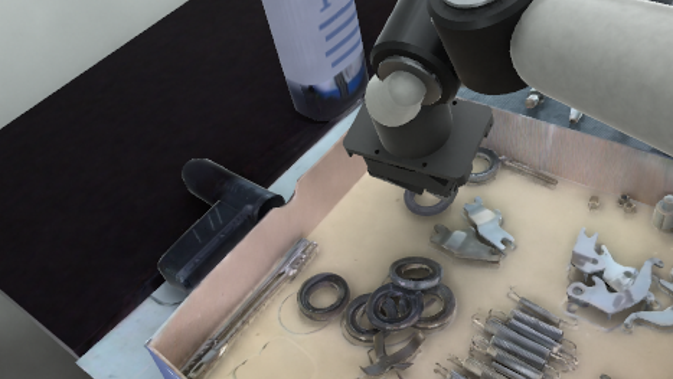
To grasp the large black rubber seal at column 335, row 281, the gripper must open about 5 cm.
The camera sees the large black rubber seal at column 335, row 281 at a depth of 57 cm.
